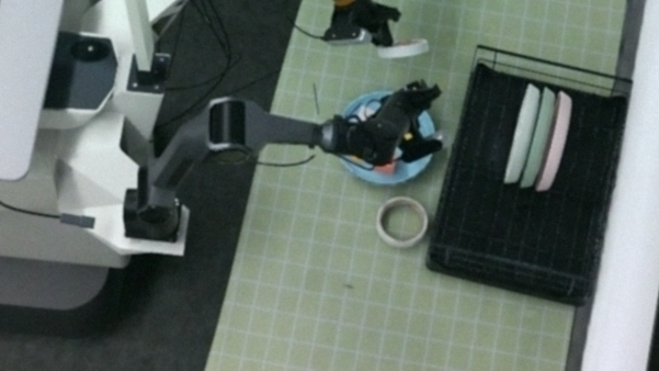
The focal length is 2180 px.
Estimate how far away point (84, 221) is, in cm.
387.9
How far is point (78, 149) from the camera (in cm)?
405.0
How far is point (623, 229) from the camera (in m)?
3.397
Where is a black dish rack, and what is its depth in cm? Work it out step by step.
Location: (526, 233)
Opposite edges: (449, 157), (612, 195)
Size in pixels = sqrt((612 - 449)**2 + (195 - 157)**2) = 167 px
Real size ~ 30.1 cm
Depth = focal length * real size / size in pixels = 2180 * 30.1 / 167 = 392.9 cm
